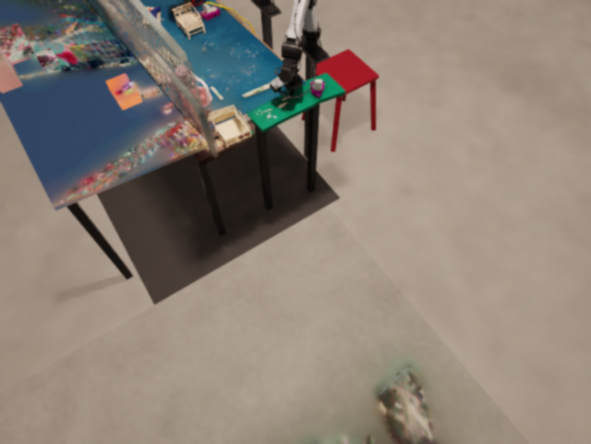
Input: So how far is the wooden chair @ [232, 131] from the little bench @ [228, 112], in m? Answer in JSON.
Output: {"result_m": 0.09}
Input: So how far is pixel [178, 18] from pixel [343, 93], in m? Answer in JSON.
Output: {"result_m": 0.99}
Input: So how far is pixel [145, 1] from pixel [326, 89], in m? Answer in JSON.
Output: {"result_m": 1.25}
